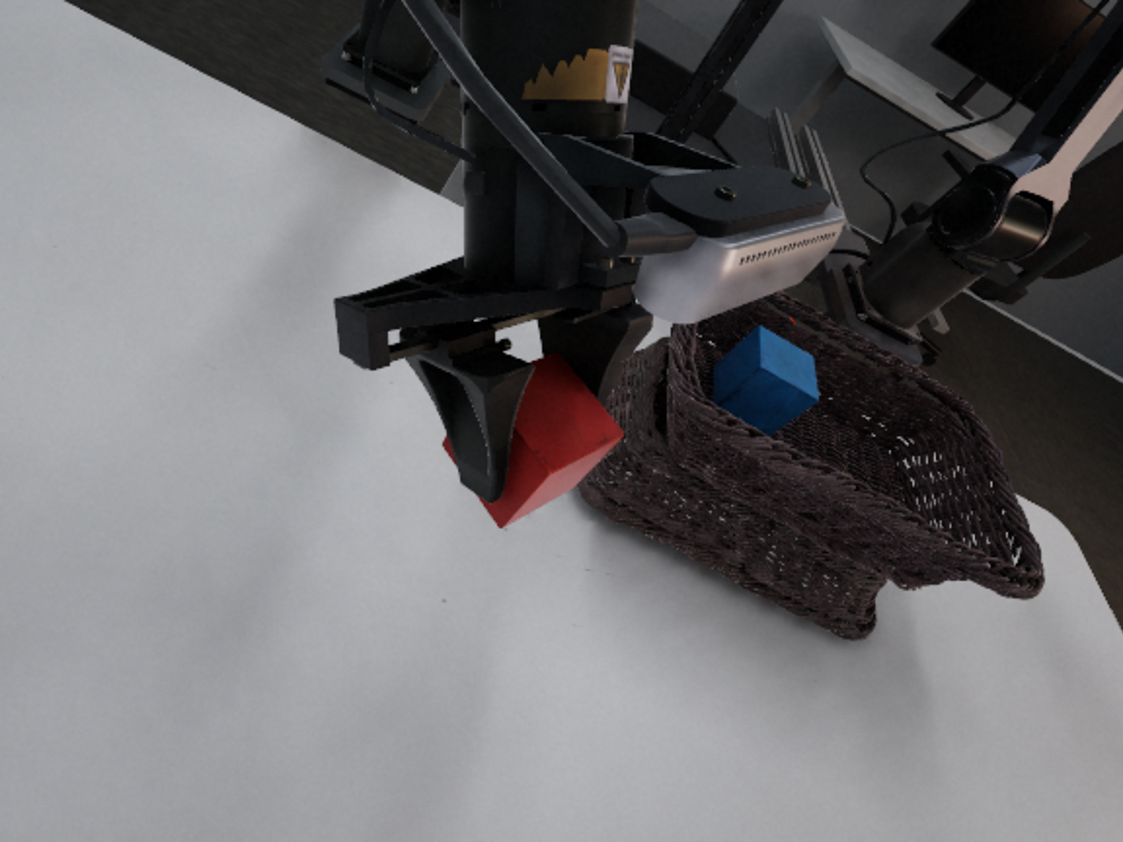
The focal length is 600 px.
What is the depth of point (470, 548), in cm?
40.2
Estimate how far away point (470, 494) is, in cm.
42.8
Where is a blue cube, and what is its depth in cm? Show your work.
Location: (786, 377)
Edges: (724, 356), (808, 407)
Apparent size = √((808 - 724)² + (407 - 356)²) = 98 px
Real size ≈ 7.0 cm
Distance = focal length · real size / apparent size = 600 · 7.0 / 98 = 42.9 cm
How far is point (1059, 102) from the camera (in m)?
0.542
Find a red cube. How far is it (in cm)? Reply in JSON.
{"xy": [560, 421], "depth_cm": 24.8}
